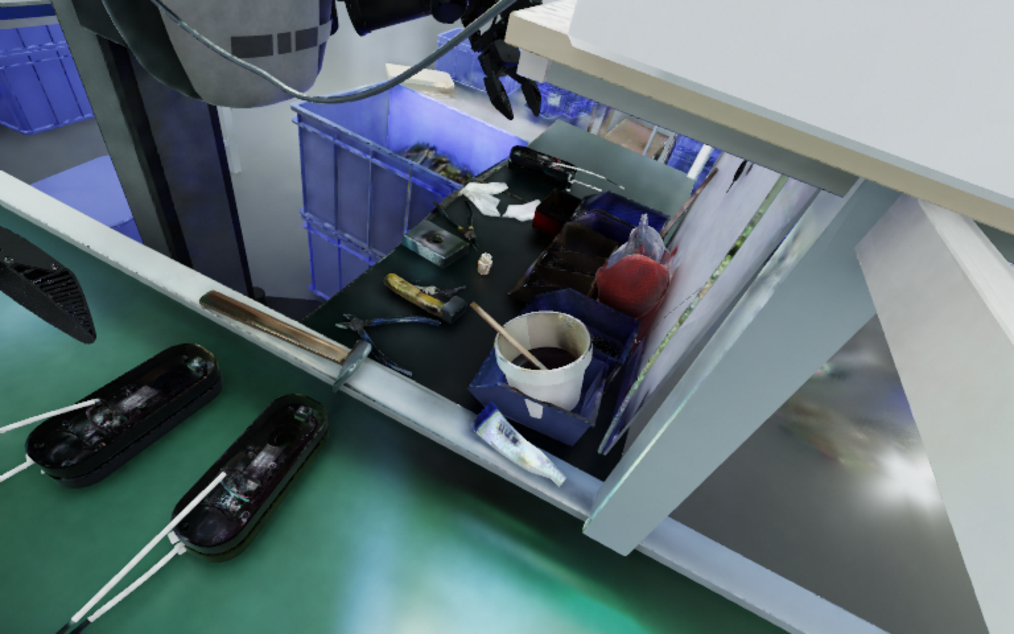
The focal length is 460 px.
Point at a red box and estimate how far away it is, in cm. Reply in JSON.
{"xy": [552, 226], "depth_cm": 102.7}
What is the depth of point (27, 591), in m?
0.419
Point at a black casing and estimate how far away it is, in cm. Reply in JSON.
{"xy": [243, 476], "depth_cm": 50.0}
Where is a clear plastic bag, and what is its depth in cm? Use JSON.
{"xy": [644, 243], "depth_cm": 76.6}
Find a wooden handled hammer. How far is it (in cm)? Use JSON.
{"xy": [281, 328], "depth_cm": 65.3}
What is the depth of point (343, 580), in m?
0.480
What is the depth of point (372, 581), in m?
0.485
